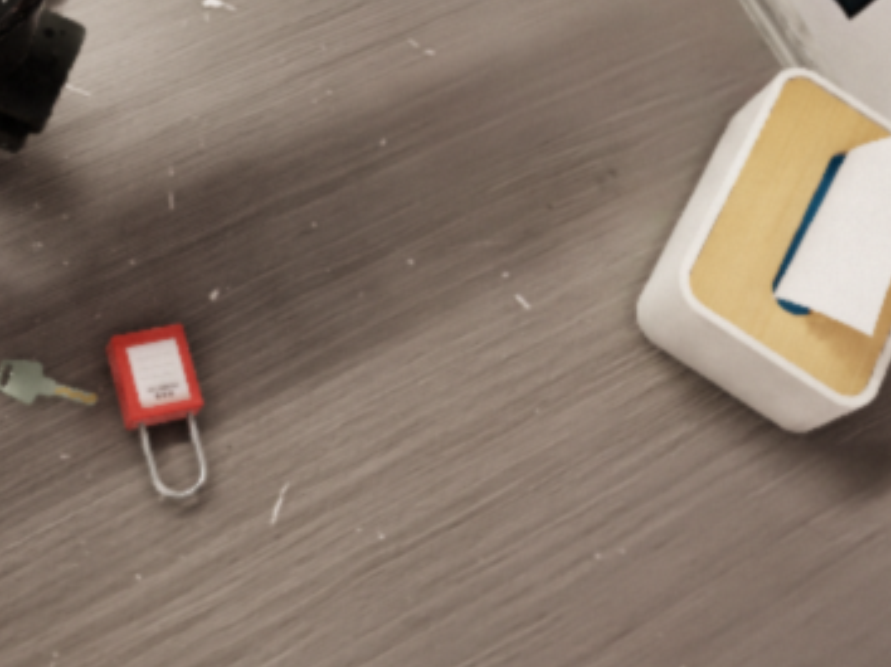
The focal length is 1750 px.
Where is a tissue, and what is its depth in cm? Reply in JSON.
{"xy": [869, 242], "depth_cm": 95.1}
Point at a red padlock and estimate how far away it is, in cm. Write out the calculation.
Location: (154, 388)
Opposite edges: (142, 330), (186, 498)
Span in pixels = sqrt((186 - 142)^2 + (498 - 330)^2) = 174 px
Actual span: about 8.8 cm
Distance = focal length * actual span / span in pixels = 1750 * 8.8 / 174 = 88.5 cm
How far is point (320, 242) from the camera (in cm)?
97.3
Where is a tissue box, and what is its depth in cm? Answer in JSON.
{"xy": [796, 388], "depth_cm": 95.1}
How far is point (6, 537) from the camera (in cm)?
87.0
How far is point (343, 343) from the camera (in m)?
0.95
